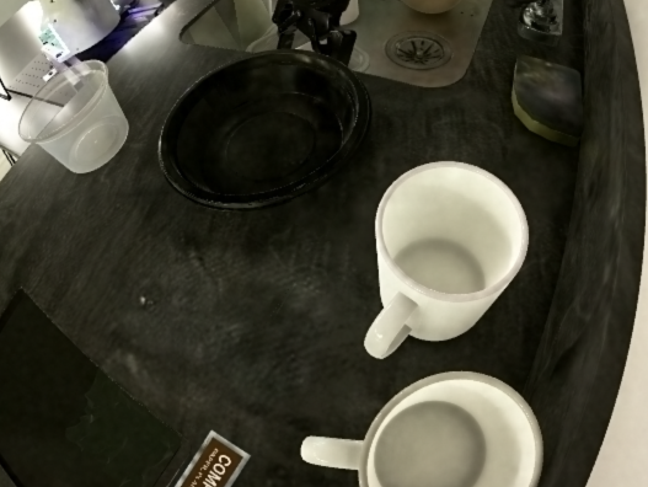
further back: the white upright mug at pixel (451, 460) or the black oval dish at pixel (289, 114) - the black oval dish
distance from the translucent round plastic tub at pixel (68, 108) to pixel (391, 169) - 367 millimetres
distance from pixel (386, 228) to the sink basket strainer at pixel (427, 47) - 547 millimetres
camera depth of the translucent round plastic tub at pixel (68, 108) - 379 millimetres
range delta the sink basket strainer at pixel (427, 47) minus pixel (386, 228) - 410 millimetres
